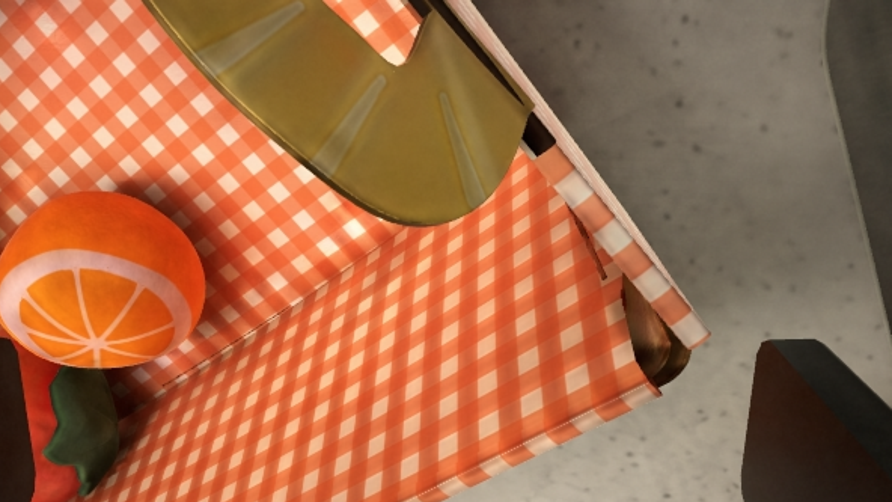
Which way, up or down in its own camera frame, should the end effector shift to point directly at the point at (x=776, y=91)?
up
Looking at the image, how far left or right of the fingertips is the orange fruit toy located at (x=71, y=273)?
left 0.083m
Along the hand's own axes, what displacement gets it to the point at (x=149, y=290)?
left 0.065m, then down 0.035m, then forward 0.125m
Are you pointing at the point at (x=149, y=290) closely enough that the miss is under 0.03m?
no
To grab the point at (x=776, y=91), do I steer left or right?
right
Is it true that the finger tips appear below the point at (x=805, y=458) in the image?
no
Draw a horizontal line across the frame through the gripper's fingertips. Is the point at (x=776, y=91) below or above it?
above
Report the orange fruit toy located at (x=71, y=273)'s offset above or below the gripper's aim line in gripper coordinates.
down 0.029m
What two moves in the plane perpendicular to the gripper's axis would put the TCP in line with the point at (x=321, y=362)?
left 0.020m, then down 0.053m
